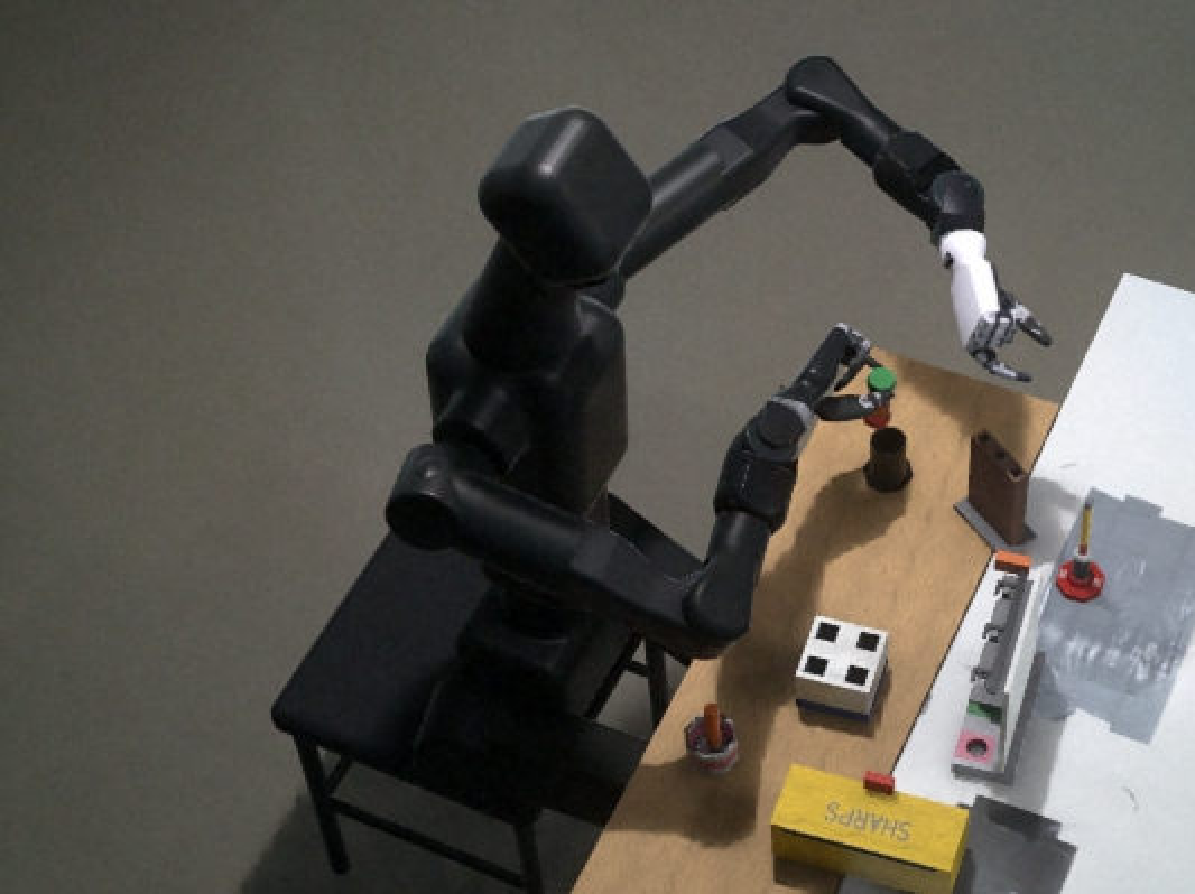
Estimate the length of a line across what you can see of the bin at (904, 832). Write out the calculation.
True size ~ 21.8 cm
Edge pixels: (778, 800), (963, 851)
Size in the image = sqrt((963 - 778)**2 + (851 - 800)**2) = 192 px
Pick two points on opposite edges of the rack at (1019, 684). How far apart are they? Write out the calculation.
True size ~ 26.5 cm
Edge pixels: (984, 779), (1030, 558)
Size in the image = sqrt((1030 - 984)**2 + (779 - 558)**2) = 226 px
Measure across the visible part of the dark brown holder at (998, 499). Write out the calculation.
True size ~ 12.8 cm
Edge pixels: (968, 467), (1035, 539)
Size in the image = sqrt((1035 - 968)**2 + (539 - 467)**2) = 98 px
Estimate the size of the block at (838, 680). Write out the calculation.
True size ~ 11.2 cm
Edge pixels: (830, 714), (852, 623)
Size in the image = sqrt((852 - 830)**2 + (714 - 623)**2) = 94 px
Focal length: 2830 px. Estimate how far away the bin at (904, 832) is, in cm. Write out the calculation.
Depth = focal length * true size / size in the image = 2830 * 21.8 / 192 = 321.3 cm
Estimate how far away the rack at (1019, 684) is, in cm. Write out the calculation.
Depth = focal length * true size / size in the image = 2830 * 26.5 / 226 = 331.8 cm
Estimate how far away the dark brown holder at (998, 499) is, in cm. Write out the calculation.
Depth = focal length * true size / size in the image = 2830 * 12.8 / 98 = 369.6 cm
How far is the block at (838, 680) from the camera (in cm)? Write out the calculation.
Depth = focal length * true size / size in the image = 2830 * 11.2 / 94 = 337.2 cm
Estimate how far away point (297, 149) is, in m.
5.030
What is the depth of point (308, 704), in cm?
377.6
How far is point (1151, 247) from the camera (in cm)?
481.5
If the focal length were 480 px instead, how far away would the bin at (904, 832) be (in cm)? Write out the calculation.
Depth = focal length * true size / size in the image = 480 * 21.8 / 192 = 54.5 cm
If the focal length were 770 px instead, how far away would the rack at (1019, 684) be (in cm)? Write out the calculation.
Depth = focal length * true size / size in the image = 770 * 26.5 / 226 = 90.3 cm
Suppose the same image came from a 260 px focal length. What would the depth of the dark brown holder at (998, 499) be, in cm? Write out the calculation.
Depth = focal length * true size / size in the image = 260 * 12.8 / 98 = 34.0 cm
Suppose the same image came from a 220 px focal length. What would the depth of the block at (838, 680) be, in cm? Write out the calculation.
Depth = focal length * true size / size in the image = 220 * 11.2 / 94 = 26.2 cm
